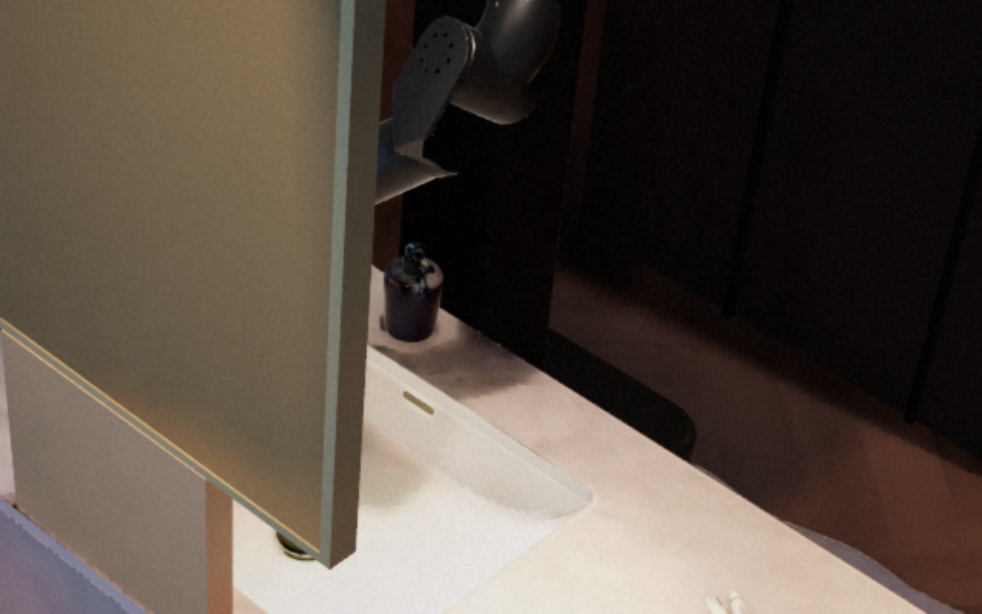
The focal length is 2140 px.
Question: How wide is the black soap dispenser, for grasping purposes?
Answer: around 7 centimeters

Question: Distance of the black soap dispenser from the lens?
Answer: around 243 centimeters

